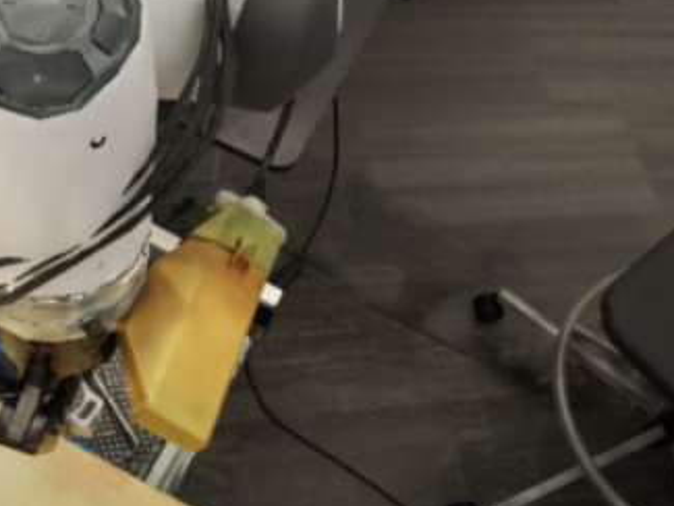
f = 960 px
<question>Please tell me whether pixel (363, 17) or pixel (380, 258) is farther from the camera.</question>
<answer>Pixel (380, 258).</answer>
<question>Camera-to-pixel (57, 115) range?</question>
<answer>About 0.32m.</answer>
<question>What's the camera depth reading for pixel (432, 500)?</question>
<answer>About 1.62m.</answer>
